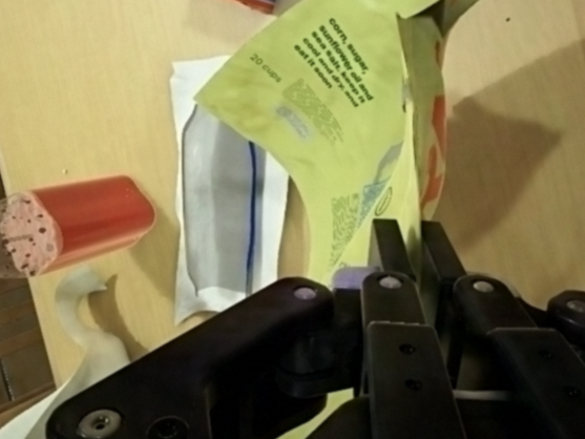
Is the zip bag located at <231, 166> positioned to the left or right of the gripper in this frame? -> Left
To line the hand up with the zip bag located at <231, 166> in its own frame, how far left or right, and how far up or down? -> 11.4cm to the left / 10.5cm down
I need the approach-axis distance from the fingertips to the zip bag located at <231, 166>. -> 41.0cm
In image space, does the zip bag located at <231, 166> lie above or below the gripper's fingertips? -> Above
